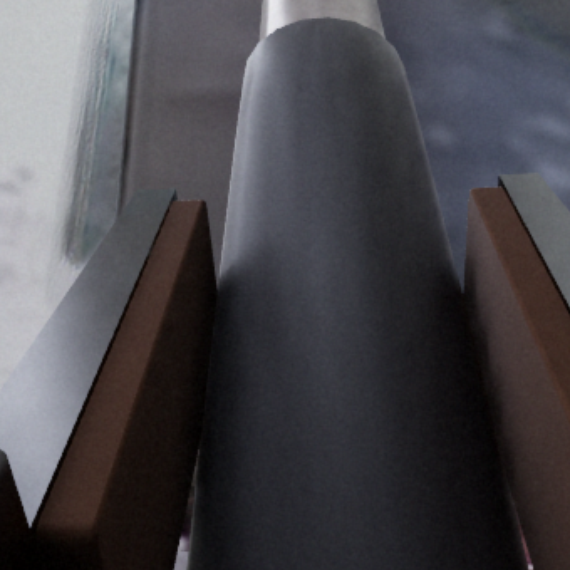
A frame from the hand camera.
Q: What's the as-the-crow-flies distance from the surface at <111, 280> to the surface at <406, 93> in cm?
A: 5.8 centimetres.
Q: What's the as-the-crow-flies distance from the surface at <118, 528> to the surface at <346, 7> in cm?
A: 9.7 centimetres.
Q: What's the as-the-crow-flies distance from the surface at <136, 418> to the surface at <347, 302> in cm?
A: 2.6 centimetres.
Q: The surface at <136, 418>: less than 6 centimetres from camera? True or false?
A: True.
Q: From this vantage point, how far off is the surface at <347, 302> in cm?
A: 7.1 centimetres.
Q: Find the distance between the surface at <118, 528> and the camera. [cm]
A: 4.4 centimetres.
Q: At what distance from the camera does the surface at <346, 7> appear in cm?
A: 12.4 centimetres.
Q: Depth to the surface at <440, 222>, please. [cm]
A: 8.9 centimetres.
